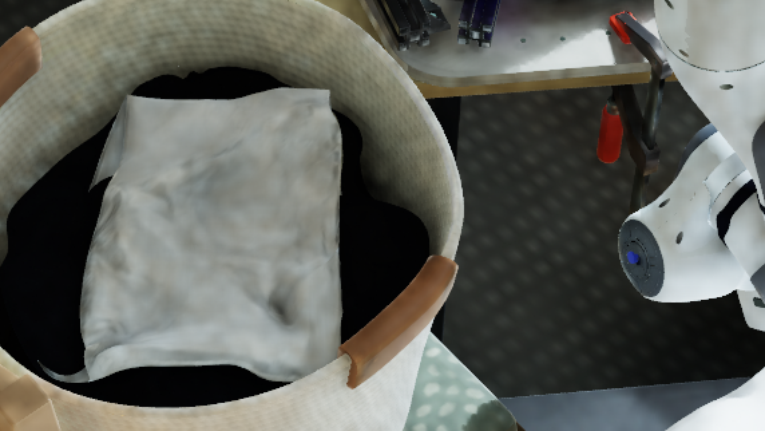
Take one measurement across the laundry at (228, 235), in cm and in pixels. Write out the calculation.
Physical size: about 19.3 cm
Edges: (92, 235), (339, 235)
Size in pixels = 339 - 92 = 247 px
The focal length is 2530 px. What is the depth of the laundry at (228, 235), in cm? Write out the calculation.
Depth = focal length * physical size / size in pixels = 2530 * 19.3 / 247 = 197.7 cm
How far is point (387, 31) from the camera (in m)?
2.349
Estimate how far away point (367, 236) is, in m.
1.971
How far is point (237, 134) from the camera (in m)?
2.008
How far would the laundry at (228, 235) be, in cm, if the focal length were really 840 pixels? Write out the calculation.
Depth = focal length * physical size / size in pixels = 840 * 19.3 / 247 = 65.6 cm
